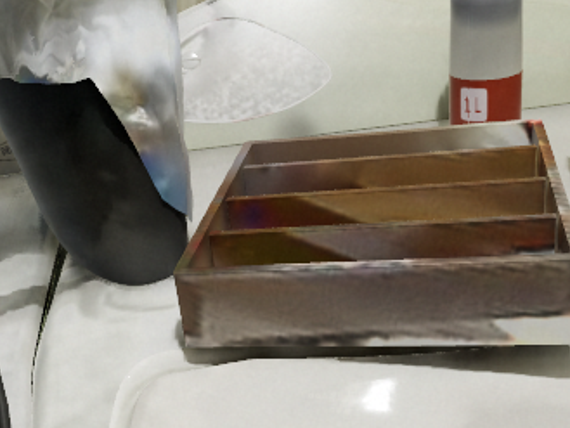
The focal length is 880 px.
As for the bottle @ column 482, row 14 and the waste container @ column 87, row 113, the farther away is the bottle.
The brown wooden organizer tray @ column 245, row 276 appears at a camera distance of 60 centimeters.
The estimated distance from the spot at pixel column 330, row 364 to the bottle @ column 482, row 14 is 41 centimeters.
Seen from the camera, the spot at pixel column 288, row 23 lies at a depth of 105 centimeters.
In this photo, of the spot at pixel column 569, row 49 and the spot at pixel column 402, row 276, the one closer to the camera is the spot at pixel column 402, row 276.
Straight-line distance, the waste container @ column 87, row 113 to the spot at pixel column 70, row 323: 16 centimeters.
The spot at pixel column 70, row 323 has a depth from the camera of 69 centimeters.
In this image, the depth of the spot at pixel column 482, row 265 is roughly 57 centimeters.
